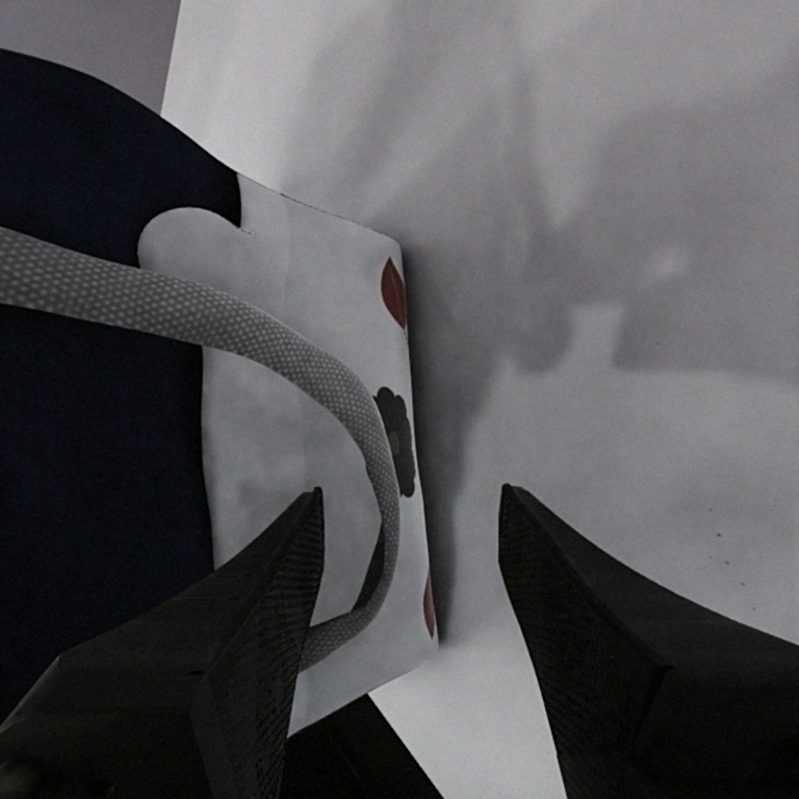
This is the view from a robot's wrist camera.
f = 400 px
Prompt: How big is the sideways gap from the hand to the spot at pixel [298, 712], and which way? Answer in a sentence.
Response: The left/right displacement of the spot at pixel [298, 712] relative to the tool tip is 4.3 cm left.

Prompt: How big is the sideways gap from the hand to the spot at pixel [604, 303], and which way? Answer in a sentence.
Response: The left/right displacement of the spot at pixel [604, 303] relative to the tool tip is 8.5 cm right.

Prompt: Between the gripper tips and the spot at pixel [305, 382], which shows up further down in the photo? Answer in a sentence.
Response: In the photo, the gripper tips appear further down.

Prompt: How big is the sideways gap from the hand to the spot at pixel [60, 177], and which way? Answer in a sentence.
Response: The left/right displacement of the spot at pixel [60, 177] relative to the tool tip is 9.4 cm left.

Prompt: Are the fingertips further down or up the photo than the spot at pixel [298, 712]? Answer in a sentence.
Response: In the photo, the fingertips appear further up.

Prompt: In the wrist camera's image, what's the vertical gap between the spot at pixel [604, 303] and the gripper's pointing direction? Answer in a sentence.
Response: According to the wrist camera, the spot at pixel [604, 303] sits relative to the claw's center line at 5.5 cm up.

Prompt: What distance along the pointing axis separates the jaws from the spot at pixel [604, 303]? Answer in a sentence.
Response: The approach-axis offset between the TCP and the spot at pixel [604, 303] is 7.5 cm.

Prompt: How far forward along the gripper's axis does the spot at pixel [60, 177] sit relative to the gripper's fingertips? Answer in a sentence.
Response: Along where the gripper points, the separation between its tips and the spot at pixel [60, 177] is 2.0 cm.

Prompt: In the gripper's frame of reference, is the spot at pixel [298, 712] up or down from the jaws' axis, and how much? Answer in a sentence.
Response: Seen from the wrist camera, the spot at pixel [298, 712] sits off the gripper axis vertically, at 9.7 cm down.

